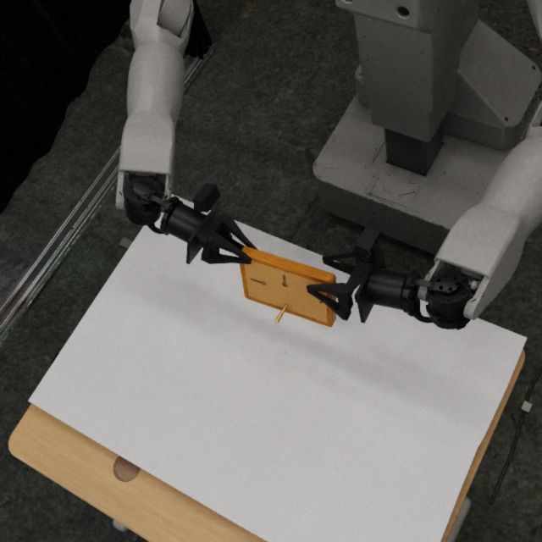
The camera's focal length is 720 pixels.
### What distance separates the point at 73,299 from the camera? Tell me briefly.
7.7 feet, roughly.

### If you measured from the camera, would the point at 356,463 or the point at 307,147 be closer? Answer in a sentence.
I'd say the point at 356,463.

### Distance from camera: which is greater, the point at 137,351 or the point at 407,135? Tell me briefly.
The point at 407,135, I'd say.

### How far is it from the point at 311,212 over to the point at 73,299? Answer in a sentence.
I'd say 2.7 feet.

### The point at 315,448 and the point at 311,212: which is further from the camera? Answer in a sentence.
The point at 311,212 is farther.

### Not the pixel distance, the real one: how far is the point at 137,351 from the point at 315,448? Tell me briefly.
1.3 feet or so.

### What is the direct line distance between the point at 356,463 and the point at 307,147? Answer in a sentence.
My estimate is 4.6 feet.

